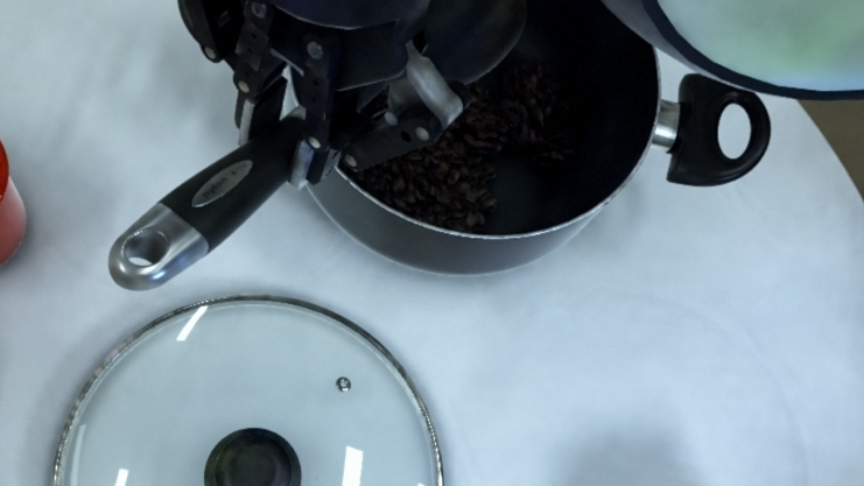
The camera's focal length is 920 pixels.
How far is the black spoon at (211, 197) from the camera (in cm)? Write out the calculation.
Physical size ≈ 2.9 cm
Edge pixels: (194, 175), (236, 230)
Size in the image = √((236 - 194)² + (230 - 175)²) = 69 px
Depth = focal length · physical size / size in the image = 920 · 2.9 / 69 = 38.7 cm
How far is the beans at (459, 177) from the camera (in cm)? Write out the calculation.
Physical size ≈ 4.4 cm
Edge pixels: (435, 178), (494, 176)
Size in the image = √((494 - 435)² + (178 - 176)²) = 59 px
Depth = focal length · physical size / size in the image = 920 · 4.4 / 59 = 68.6 cm
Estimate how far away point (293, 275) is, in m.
0.64
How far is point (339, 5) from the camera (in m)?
0.29
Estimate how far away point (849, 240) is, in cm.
70.0
